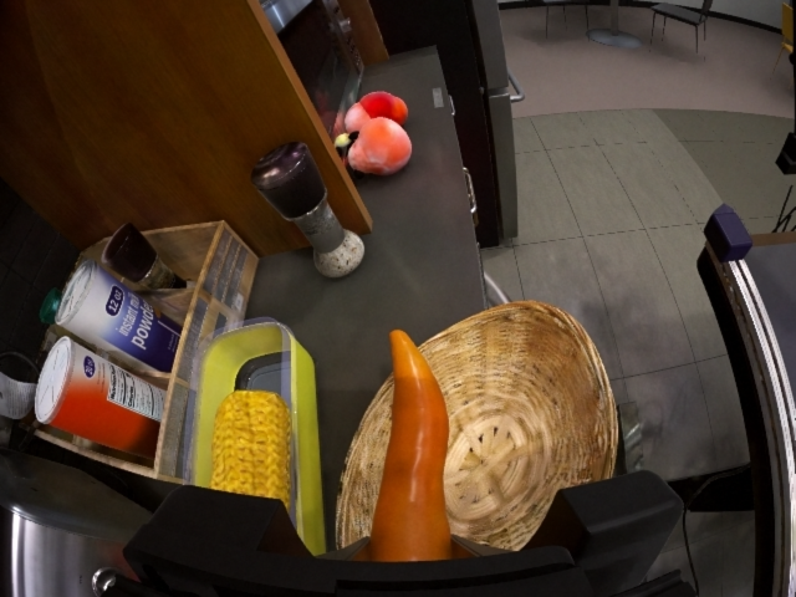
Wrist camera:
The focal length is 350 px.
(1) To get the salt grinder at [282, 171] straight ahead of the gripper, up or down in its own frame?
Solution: Up
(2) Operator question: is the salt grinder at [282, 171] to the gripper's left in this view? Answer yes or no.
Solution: Yes
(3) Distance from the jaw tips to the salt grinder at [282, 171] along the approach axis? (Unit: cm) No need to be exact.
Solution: About 18 cm
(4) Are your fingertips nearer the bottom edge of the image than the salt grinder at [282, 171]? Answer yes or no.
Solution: Yes
